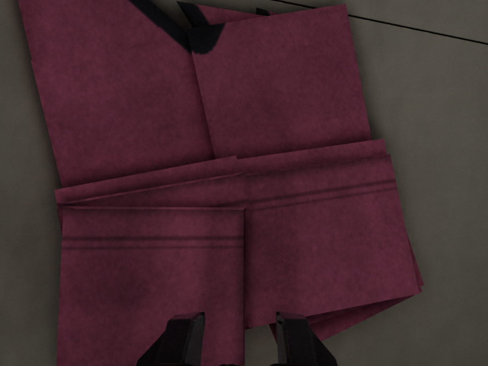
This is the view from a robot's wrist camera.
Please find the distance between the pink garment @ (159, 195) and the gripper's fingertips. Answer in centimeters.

approximately 7.6 centimeters

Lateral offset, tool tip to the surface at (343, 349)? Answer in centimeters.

right by 5.9 centimeters

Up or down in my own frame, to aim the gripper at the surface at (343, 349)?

down

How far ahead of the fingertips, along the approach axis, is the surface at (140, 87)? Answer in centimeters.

approximately 8.1 centimeters

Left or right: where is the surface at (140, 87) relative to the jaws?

left

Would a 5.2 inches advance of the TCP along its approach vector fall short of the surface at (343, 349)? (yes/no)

no

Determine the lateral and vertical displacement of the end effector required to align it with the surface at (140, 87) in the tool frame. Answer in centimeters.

left by 5.4 centimeters, up by 8.5 centimeters

